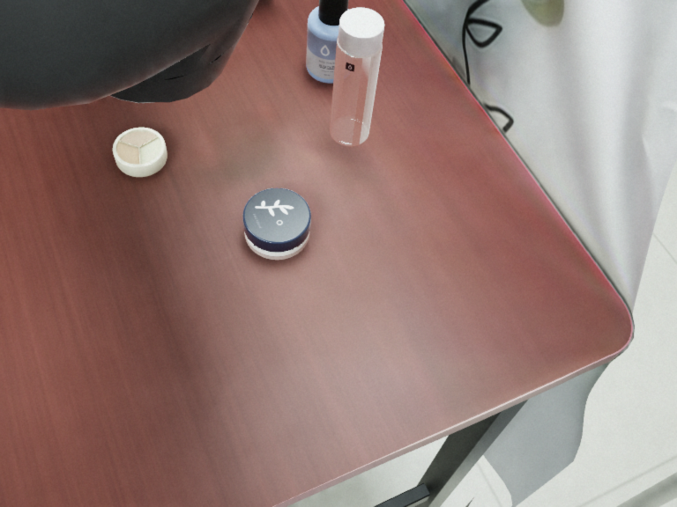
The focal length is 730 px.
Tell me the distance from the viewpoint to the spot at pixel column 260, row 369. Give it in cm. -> 54.7
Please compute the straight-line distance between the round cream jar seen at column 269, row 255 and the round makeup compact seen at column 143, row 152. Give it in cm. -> 14.7
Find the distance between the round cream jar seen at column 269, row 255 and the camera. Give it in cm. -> 59.2
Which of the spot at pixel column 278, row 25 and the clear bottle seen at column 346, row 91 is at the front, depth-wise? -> clear bottle seen at column 346, row 91
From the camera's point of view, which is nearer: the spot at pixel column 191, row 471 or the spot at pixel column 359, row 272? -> spot at pixel column 191, row 471
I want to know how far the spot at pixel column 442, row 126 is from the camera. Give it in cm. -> 68.6
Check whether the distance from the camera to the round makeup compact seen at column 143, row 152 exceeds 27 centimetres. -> Yes
